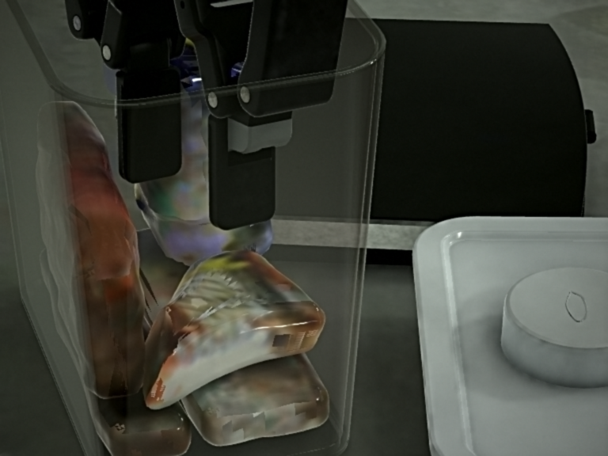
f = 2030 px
How far from pixel [590, 407] is pixel [300, 38] in inches? -> 6.3 in.
Depth of pixel [300, 38] from the viewer in inches? -> 23.4 in.
So how far away from us is pixel [576, 3] in this picture in inches? -> 39.3 in.
How far off is pixel [177, 39] from whoever took this picture in inches? -> 26.6 in.
